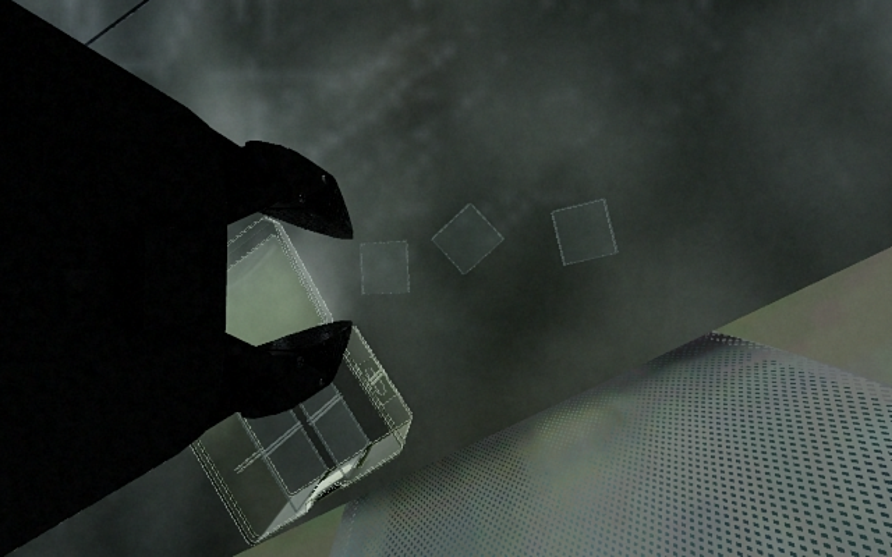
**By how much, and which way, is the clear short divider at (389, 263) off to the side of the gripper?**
right by 0.5 inches

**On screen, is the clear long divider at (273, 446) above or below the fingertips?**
below

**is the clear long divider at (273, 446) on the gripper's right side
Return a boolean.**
false

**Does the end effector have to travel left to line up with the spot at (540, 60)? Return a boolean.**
false

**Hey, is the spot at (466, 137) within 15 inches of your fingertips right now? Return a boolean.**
true

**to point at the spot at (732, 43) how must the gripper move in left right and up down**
right by 12.4 inches / up by 8.0 inches

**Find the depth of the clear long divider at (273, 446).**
9.1 inches

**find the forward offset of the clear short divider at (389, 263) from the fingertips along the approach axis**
2.3 inches

